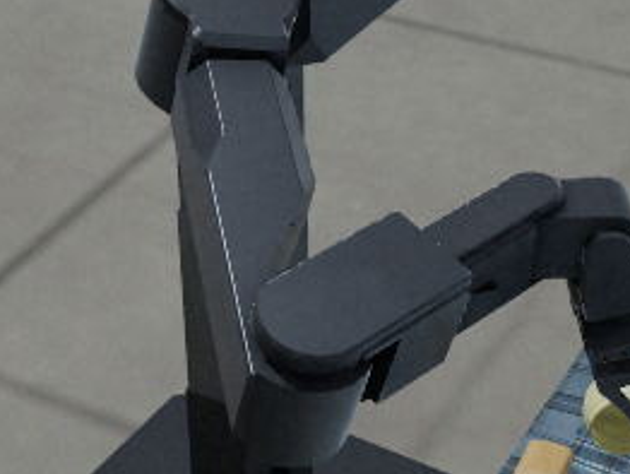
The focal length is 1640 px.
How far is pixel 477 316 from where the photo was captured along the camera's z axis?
1.244 metres

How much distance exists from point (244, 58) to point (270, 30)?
3.2cm

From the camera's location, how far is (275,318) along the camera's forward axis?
109.5cm

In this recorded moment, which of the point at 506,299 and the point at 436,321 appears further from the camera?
the point at 506,299

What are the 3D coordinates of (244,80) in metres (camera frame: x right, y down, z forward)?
(-0.056, -0.122, 1.293)

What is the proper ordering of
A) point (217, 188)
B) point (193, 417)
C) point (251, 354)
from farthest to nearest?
point (193, 417), point (217, 188), point (251, 354)

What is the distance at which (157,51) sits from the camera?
1.351m

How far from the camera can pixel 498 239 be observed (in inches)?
48.53

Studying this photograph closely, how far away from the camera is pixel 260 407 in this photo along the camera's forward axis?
110.4 cm

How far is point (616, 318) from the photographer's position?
1.324 metres

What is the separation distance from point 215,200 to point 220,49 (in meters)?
0.164

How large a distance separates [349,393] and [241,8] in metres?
0.378

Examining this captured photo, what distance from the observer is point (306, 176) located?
124.6 cm

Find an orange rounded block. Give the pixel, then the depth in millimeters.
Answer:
(544, 460), 1513 millimeters

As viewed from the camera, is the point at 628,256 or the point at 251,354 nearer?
the point at 251,354

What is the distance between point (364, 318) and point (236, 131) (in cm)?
21.5

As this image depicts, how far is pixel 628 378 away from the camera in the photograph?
1.316 meters

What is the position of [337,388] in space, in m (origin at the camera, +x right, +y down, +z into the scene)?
(0.015, 0.101, 1.090)
